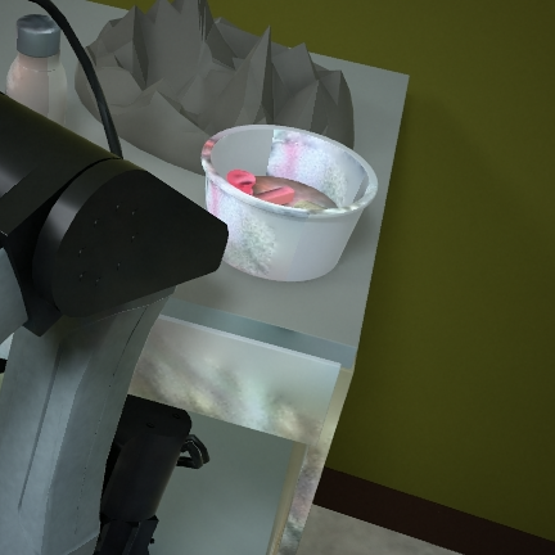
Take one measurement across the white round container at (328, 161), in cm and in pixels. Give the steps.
True size ≈ 8.5 cm
Opposite edges: (205, 202), (369, 202)
Size in pixels = 369 − 205 = 164 px
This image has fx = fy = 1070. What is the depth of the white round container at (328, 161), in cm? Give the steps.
Distance = focal length × true size ÷ size in pixels = 1070 × 8.5 ÷ 164 = 55.5 cm
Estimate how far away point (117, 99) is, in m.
0.69
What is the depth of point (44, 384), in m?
0.49
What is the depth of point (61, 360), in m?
0.48
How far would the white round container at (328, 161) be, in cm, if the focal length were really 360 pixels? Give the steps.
Distance = focal length × true size ÷ size in pixels = 360 × 8.5 ÷ 164 = 18.7 cm
